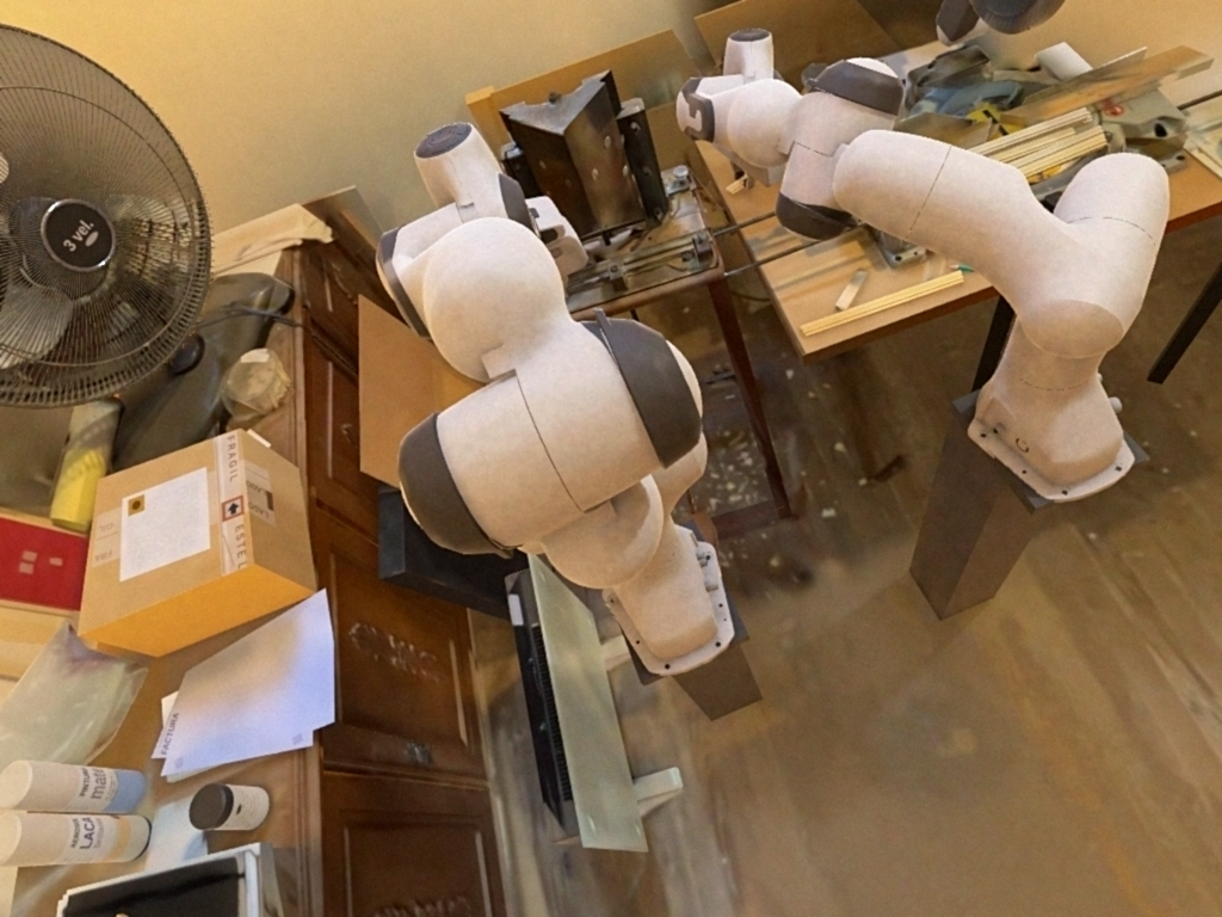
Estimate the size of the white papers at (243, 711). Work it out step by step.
Physical size ~ 31.9 cm
Opposite edges: (167, 757), (334, 657)
Size in the image = sqrt((334 - 167)**2 + (757 - 657)**2) = 195 px
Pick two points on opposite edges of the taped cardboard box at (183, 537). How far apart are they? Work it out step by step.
Physical size ~ 33.0 cm
Opposite edges: (155, 459), (217, 633)
Size in the image = sqrt((217 - 155)**2 + (633 - 459)**2) = 185 px
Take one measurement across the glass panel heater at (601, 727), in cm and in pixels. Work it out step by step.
Physical size ~ 58.2 cm
Opposite edges: (579, 599), (622, 849)
Size in the image = sqrt((622 - 579)**2 + (849 - 599)**2) = 254 px
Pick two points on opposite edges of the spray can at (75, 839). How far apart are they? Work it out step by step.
Physical size ~ 6.7 cm
Opposite edges: (75, 814), (75, 863)
Size in the image = 863 - 814 = 49 px
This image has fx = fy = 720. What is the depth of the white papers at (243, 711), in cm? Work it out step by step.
Distance from the camera = focal length * physical size / size in the image = 720 * 31.9 / 195 = 117.8 cm
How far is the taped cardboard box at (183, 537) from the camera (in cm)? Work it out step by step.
Distance from the camera = focal length * physical size / size in the image = 720 * 33.0 / 185 = 128.4 cm
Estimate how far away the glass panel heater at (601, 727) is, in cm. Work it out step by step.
Distance from the camera = focal length * physical size / size in the image = 720 * 58.2 / 254 = 165.0 cm
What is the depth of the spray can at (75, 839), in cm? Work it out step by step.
Distance from the camera = focal length * physical size / size in the image = 720 * 6.7 / 49 = 98.4 cm
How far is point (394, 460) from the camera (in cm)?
168.8
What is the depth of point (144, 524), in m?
1.226
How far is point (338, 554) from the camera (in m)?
1.468
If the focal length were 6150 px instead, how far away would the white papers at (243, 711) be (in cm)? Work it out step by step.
Distance from the camera = focal length * physical size / size in the image = 6150 * 31.9 / 195 = 1006.1 cm
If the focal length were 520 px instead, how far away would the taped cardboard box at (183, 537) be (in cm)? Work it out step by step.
Distance from the camera = focal length * physical size / size in the image = 520 * 33.0 / 185 = 92.8 cm
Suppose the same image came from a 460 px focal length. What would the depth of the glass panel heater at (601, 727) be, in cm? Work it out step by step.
Distance from the camera = focal length * physical size / size in the image = 460 * 58.2 / 254 = 105.4 cm
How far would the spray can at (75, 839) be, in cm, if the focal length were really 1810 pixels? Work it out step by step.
Distance from the camera = focal length * physical size / size in the image = 1810 * 6.7 / 49 = 247.5 cm
